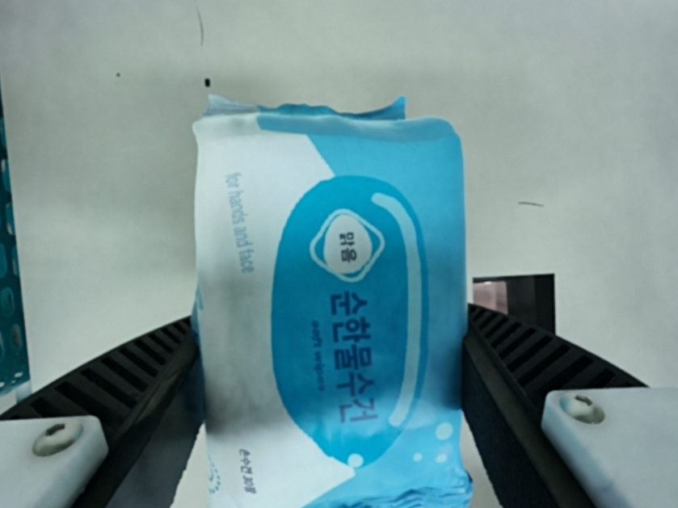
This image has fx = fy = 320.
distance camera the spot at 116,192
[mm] Approximately 219 mm
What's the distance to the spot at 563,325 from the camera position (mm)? Approximately 249 mm
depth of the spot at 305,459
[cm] Approximately 8.7 cm
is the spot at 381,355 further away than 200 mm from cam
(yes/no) No
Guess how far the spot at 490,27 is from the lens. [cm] Approximately 24.1 cm
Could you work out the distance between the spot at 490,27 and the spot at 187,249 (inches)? Approximately 11.0 in
